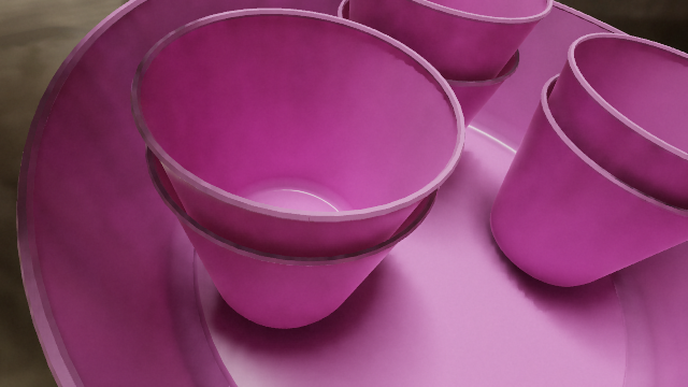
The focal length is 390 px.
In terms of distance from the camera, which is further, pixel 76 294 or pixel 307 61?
pixel 307 61

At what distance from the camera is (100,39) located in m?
0.12

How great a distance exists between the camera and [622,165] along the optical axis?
0.12 m

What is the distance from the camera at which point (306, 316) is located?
0.419ft

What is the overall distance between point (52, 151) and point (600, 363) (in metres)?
0.20

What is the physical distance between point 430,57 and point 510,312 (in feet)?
0.36

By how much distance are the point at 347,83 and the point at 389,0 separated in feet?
0.10

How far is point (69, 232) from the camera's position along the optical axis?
8.8 centimetres

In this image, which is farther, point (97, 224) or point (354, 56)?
point (354, 56)

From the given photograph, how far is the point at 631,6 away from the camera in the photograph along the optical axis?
1.042 feet

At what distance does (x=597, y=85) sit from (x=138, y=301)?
19.4 cm

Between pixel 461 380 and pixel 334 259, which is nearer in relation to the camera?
pixel 334 259

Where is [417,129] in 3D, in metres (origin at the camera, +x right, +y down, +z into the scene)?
(0.023, -0.020, 0.120)

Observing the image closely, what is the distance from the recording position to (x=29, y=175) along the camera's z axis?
0.08 m

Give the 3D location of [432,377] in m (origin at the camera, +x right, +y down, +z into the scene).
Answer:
(0.032, 0.067, 0.143)

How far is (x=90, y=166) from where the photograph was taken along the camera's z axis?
10.9 centimetres

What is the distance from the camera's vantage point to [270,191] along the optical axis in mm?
161
